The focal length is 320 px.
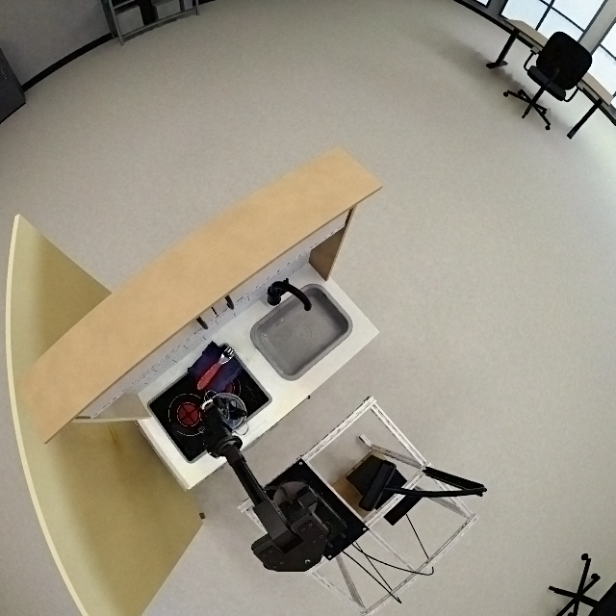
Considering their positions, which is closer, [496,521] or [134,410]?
[134,410]

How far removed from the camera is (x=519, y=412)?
58.89 inches

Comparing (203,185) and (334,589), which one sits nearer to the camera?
(334,589)

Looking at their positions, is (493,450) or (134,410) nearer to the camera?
(134,410)

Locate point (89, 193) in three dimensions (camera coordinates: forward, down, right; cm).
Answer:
(167.1, -75.1, -144.3)

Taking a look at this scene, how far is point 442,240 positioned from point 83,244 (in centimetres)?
216.1

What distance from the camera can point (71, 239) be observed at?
61.68 inches

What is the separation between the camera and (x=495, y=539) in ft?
4.12

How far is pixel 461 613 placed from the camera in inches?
43.07

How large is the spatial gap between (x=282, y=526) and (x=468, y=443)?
1.44 meters

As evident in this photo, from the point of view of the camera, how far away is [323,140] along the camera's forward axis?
6.343ft

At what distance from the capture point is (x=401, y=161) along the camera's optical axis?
1.94 m

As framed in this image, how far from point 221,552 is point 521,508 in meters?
1.66

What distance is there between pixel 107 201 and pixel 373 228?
165.3cm

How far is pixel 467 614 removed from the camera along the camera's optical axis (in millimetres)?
1090

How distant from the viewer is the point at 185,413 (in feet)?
2.42

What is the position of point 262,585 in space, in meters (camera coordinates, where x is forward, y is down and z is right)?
(1.127, 1.344, -0.221)
